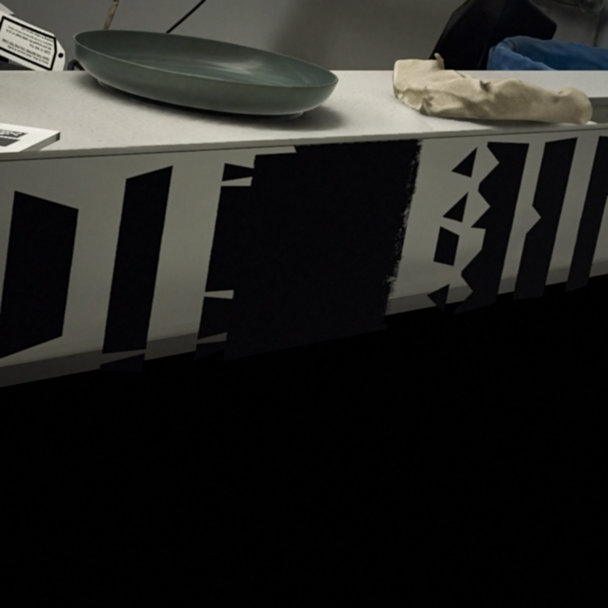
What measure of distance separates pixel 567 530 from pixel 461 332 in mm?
640

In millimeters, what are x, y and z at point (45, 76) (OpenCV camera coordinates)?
(-237, -208, 1483)

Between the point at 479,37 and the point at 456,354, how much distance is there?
6.424ft

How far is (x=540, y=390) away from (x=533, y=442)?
0.133 feet

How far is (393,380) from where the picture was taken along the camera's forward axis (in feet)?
3.203

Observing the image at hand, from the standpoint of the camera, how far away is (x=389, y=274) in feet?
2.998

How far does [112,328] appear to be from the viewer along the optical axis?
75.6 centimetres

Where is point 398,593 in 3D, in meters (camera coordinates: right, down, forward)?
(0.081, 0.249, 1.390)

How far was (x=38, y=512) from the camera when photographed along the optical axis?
0.777 meters

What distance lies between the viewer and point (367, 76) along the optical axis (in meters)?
1.830

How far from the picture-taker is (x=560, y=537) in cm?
159.5

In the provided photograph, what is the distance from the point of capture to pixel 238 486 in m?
0.891

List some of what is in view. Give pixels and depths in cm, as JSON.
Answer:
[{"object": "crumpled cloth", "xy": [465, 95], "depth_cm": 163.4}, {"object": "grey-green plate", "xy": [182, 71], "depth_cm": 160.3}]

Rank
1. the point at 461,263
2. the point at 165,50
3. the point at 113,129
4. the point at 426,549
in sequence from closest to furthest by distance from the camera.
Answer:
the point at 461,263 → the point at 113,129 → the point at 426,549 → the point at 165,50

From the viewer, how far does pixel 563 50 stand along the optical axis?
2.914m

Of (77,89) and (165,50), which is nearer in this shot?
(77,89)

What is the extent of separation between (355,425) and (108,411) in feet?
0.693

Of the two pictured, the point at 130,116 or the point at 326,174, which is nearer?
the point at 326,174
